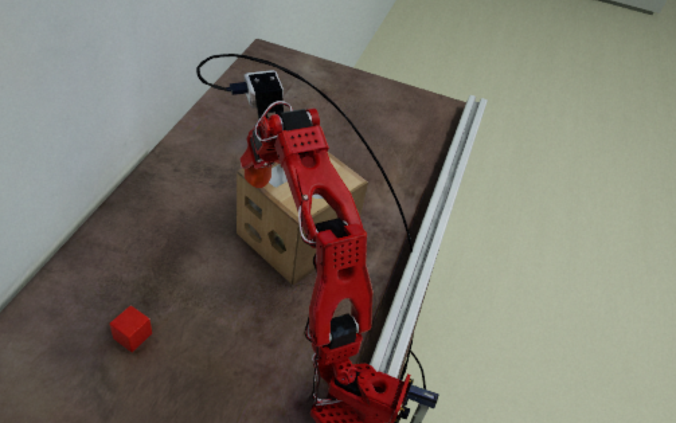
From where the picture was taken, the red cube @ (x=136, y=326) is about 77.0 cm away.
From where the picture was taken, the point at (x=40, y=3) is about 71.6 cm away.
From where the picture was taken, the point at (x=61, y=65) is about 78.8 cm away.
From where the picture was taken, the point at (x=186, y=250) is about 91.5 cm away.
